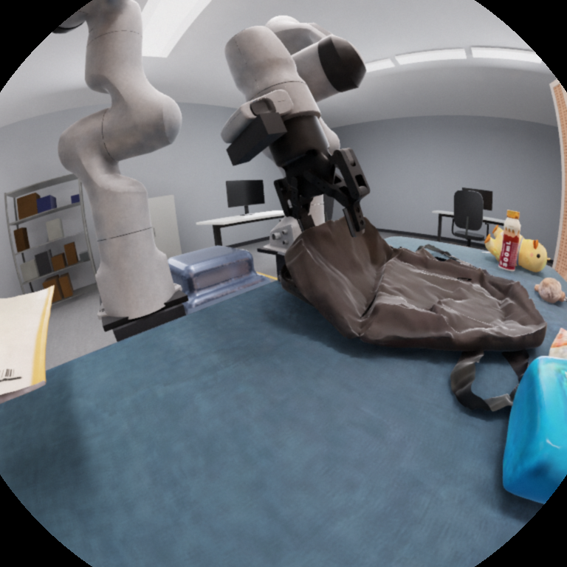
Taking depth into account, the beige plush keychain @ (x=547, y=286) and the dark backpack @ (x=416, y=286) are 32.9 cm apart.
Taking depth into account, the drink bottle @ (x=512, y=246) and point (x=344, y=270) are 53.2 cm apart.
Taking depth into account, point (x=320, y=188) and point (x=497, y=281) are 38.4 cm apart.
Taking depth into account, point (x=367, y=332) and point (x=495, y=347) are 15.6 cm apart.
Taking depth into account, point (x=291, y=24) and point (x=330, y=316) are 57.4 cm apart.
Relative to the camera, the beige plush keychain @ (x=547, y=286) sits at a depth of 26.0 cm.
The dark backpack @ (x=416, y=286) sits 34.3 cm from the camera.
